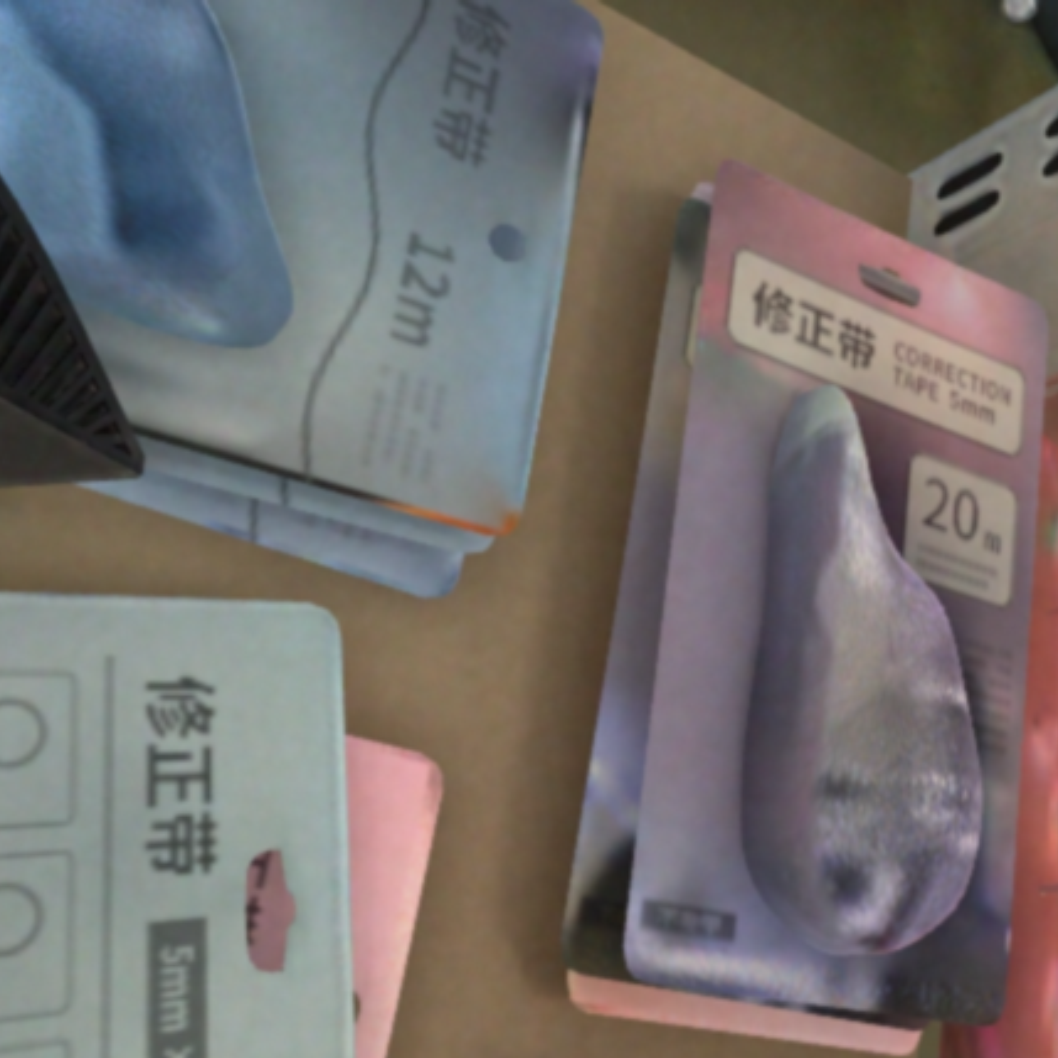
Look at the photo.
Give the true size of the purple pack near (780, 866) along its longest axis. -> 14.9 centimetres
